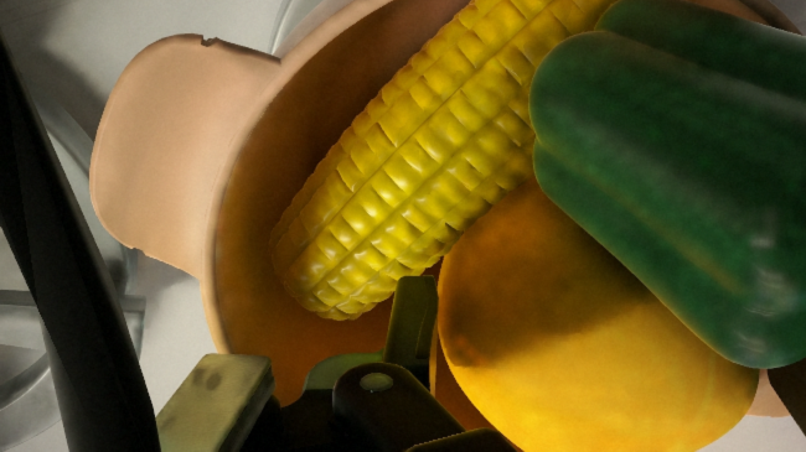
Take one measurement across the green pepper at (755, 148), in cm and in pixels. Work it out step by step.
Actual size ≈ 4.8 cm
Edges: (699, 337), (791, 32)
Size in the image = sqrt((791 - 699)^2 + (337 - 32)^2) = 319 px
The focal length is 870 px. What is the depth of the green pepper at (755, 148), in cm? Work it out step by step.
Depth = focal length * actual size / size in the image = 870 * 4.8 / 319 = 13.1 cm
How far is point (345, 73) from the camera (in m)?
0.180
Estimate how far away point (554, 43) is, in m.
0.153
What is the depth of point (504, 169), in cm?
16.1
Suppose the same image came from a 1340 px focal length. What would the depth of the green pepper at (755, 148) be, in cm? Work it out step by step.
Depth = focal length * actual size / size in the image = 1340 * 4.8 / 319 = 20.2 cm
